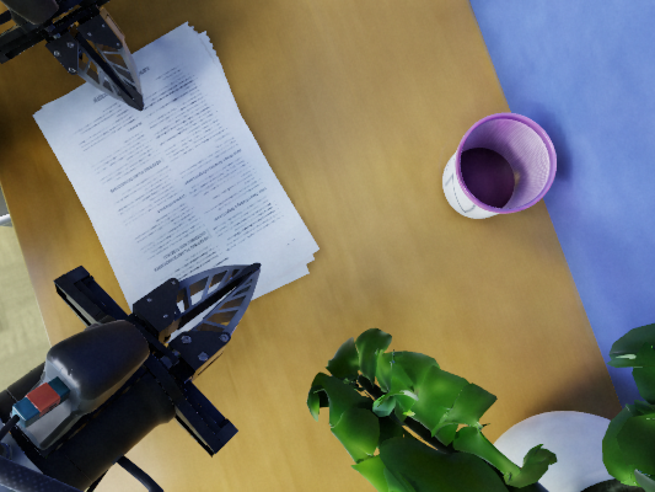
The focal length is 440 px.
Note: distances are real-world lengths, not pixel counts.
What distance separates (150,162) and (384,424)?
1.282 ft

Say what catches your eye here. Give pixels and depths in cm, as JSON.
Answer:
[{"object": "purple-rimmed container", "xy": [514, 178], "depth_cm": 46.9}]

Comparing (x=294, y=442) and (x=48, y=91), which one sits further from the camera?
(x=48, y=91)

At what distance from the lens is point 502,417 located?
46.6 cm

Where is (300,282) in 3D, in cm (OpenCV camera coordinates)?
(-2.9, 4.0, 48.8)

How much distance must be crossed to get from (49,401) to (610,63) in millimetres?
395

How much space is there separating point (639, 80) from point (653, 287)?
16.3cm

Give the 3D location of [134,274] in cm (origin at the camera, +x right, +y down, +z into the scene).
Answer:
(-21.2, 3.2, 49.9)

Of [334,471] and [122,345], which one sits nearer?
[122,345]

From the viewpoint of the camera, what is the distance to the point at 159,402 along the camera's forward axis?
256 millimetres

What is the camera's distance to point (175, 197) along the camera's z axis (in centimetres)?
49.9

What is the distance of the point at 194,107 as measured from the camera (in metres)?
0.502

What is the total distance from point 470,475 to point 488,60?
1.393ft

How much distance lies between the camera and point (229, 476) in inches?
19.05

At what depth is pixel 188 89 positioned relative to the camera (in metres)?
0.504

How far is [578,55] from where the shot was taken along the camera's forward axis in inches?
13.37

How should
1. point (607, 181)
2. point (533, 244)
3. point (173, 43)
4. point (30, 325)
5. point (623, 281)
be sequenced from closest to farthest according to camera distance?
point (607, 181) < point (623, 281) < point (533, 244) < point (173, 43) < point (30, 325)

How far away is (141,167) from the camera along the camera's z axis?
0.503 m
